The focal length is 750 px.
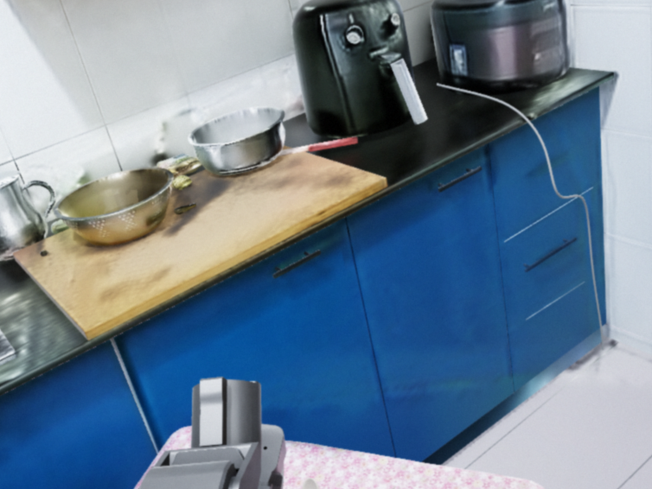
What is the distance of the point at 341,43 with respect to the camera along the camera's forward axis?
1.538 metres

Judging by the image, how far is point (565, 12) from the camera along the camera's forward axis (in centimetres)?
169.8

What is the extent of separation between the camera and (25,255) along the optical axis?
1432 mm

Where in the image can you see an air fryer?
(344, 41)

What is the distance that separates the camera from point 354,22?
1523 mm

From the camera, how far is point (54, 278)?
1.316 metres

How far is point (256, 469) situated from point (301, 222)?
2.609 ft

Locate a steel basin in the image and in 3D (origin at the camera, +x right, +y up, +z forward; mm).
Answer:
[218, 154], at (-221, 185, 1531)

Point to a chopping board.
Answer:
(76, 266)

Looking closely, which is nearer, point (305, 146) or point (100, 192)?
point (100, 192)

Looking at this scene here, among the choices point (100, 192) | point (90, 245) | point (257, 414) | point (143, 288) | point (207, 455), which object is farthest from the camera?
point (100, 192)

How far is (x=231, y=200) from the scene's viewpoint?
1.468 m

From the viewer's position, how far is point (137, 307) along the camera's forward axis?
1175 millimetres

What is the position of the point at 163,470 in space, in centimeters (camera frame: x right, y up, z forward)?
(-11.4, -15.8, 52.4)

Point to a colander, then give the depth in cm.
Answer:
[116,220], 133.1 cm

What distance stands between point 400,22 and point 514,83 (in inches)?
12.52

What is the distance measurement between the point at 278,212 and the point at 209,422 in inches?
32.19

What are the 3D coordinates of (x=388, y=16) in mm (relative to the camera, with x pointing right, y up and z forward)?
(130, 474, 1552)

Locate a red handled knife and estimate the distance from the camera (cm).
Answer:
(321, 147), 162.5 cm

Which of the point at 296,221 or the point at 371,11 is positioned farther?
the point at 371,11

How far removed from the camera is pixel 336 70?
1568 mm

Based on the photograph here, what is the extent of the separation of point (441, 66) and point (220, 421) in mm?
1414
